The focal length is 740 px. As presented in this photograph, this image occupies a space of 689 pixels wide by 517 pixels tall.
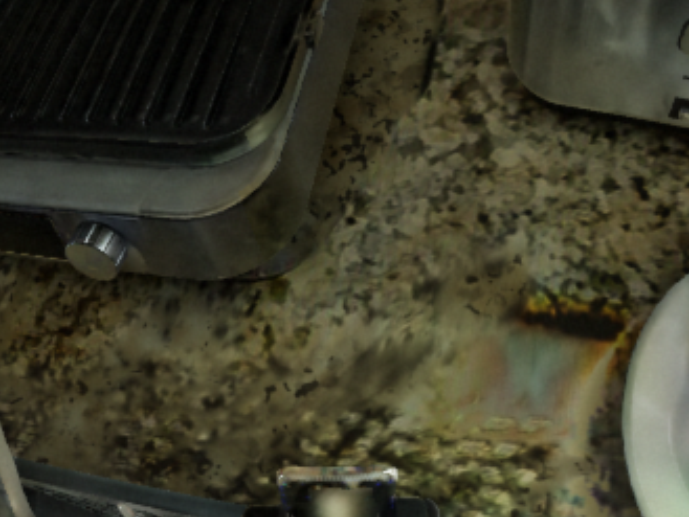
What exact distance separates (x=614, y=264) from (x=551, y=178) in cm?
6.0

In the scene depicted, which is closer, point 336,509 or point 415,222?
point 336,509

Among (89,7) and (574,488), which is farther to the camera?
(89,7)

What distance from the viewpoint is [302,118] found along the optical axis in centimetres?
36.2

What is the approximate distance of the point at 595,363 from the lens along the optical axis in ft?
1.14

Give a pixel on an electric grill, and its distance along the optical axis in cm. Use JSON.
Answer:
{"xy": [143, 63], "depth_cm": 35.5}

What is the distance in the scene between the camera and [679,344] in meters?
0.33

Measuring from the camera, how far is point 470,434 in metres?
0.34

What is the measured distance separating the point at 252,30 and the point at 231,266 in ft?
0.39

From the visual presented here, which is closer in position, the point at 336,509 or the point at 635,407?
the point at 336,509

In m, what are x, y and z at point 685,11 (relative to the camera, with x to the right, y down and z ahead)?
(0.157, -0.116, 0.305)

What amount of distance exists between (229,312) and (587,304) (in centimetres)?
18.5

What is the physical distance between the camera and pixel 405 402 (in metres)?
0.35

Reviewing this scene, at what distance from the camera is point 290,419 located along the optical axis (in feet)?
1.16

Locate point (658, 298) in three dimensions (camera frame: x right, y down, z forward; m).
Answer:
(0.162, 0.019, 0.358)

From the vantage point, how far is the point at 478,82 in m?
0.43

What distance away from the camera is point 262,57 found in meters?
0.34

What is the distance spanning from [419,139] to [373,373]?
141 mm
